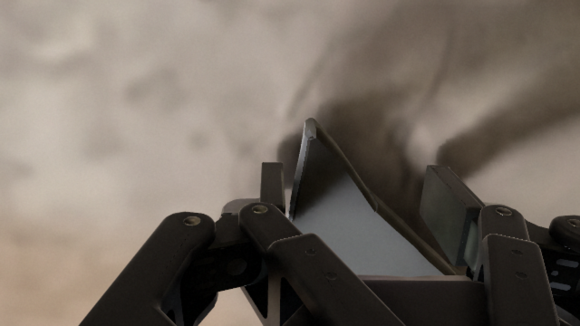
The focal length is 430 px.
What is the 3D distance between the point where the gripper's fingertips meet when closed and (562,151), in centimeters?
8.9

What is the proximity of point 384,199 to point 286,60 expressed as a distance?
0.240 feet

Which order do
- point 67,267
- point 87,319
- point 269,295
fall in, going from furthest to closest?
point 67,267, point 269,295, point 87,319

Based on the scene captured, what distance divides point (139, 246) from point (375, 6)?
13.8cm

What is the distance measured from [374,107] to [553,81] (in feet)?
0.225

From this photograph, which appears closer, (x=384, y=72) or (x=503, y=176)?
(x=384, y=72)

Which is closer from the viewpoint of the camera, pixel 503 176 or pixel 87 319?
pixel 87 319

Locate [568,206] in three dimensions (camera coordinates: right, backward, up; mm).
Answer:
(124, -189, -19)

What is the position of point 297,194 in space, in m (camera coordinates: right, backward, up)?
(0.003, -0.155, -0.011)

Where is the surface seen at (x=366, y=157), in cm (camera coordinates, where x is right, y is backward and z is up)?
(3.1, -17.3, 0.2)

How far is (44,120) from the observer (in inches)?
6.28

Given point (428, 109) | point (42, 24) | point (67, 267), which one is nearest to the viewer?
point (42, 24)

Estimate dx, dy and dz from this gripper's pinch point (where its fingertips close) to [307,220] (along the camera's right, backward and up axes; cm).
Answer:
(-1.8, 1.5, -1.4)

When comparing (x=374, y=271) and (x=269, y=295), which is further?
(x=374, y=271)

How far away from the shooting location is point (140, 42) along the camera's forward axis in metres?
0.149

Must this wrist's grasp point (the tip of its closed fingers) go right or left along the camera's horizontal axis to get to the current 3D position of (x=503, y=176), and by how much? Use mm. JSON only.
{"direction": "right", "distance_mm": 66}

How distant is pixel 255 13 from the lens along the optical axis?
14.6cm

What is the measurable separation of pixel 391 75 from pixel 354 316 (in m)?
0.104

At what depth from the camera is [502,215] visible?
124 millimetres

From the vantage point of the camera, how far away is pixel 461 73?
0.160 metres

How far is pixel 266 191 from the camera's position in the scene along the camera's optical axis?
0.457 feet

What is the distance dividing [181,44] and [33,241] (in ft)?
0.360

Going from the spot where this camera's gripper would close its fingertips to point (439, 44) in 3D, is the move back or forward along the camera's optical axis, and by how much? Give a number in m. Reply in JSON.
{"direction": "back", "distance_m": 0.020}

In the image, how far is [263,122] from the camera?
16.4 cm

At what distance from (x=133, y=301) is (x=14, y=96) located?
110mm

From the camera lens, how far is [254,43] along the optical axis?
0.495 feet

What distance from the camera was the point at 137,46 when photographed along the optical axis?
149 mm
